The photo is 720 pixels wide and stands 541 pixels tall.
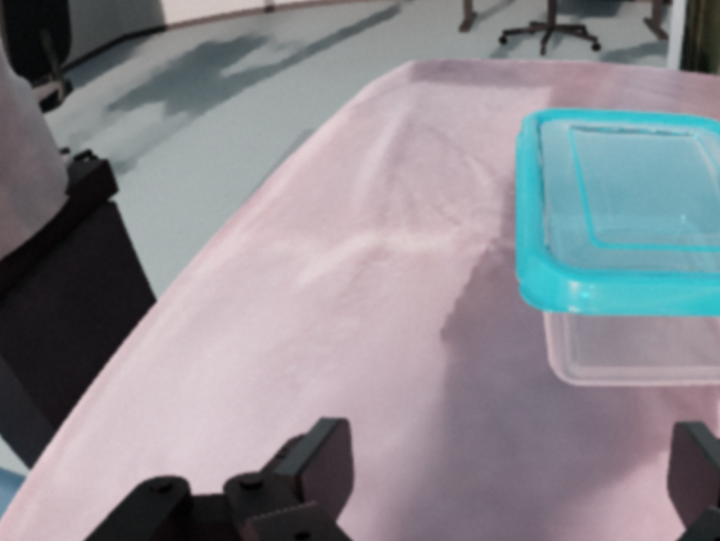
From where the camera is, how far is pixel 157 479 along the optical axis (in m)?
0.104

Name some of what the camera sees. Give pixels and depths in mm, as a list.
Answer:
- turquoise-rimmed lid (626,233): 165 mm

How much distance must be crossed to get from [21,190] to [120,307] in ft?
0.407

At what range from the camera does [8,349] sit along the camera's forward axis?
31.3 cm

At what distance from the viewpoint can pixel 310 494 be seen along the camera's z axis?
0.114m

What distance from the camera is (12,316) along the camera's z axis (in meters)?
0.316

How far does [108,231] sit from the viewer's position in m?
0.394

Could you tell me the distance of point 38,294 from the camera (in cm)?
33.6

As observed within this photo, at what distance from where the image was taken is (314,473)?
118 millimetres

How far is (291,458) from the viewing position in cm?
11.9

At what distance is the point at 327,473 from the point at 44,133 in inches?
14.15

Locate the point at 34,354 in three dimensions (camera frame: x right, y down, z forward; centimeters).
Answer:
(-22.0, 5.1, 33.4)

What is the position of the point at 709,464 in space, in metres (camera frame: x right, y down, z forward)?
(0.071, 0.040, 0.095)
